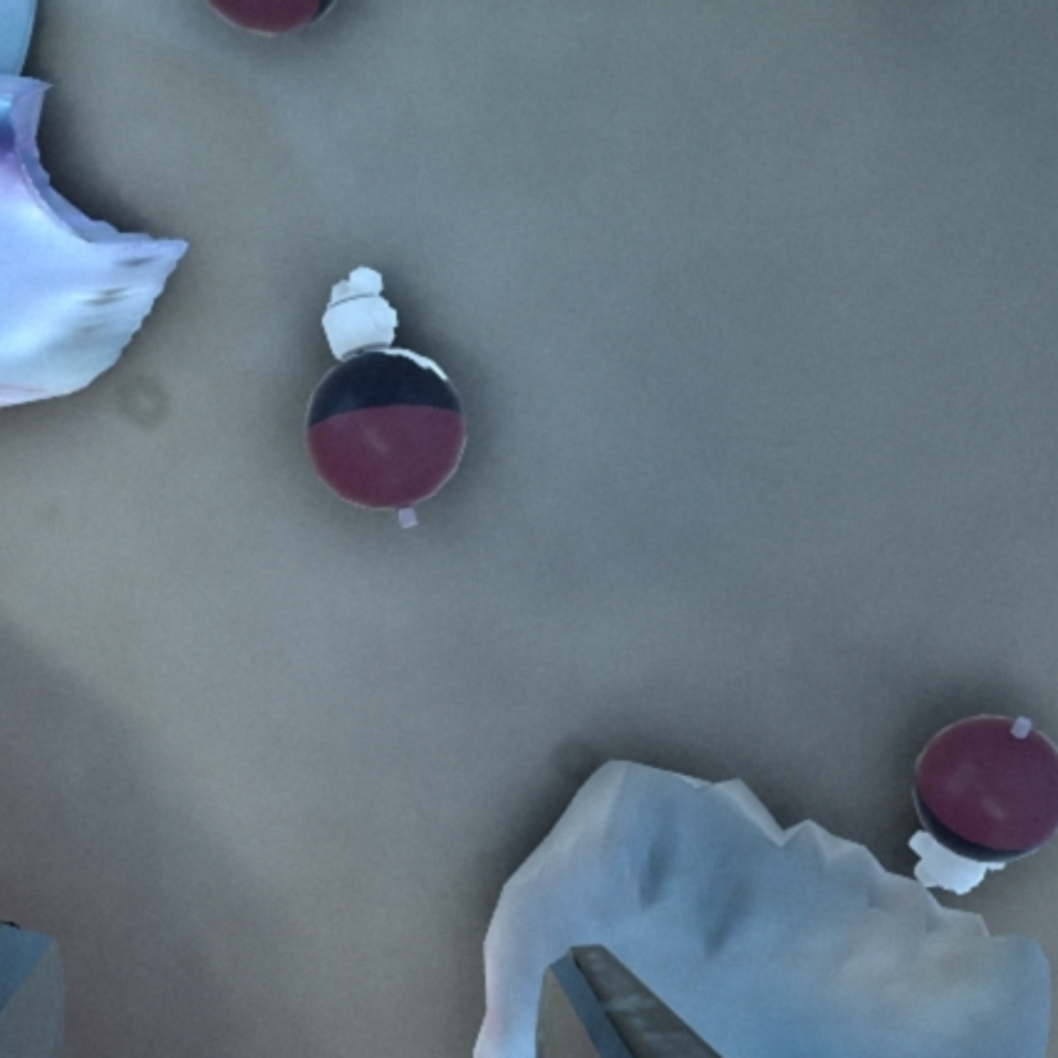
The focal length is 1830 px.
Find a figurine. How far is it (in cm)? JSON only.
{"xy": [365, 415], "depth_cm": 22.5}
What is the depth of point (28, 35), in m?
0.226
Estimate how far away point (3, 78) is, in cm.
22.1
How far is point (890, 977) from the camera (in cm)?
20.9
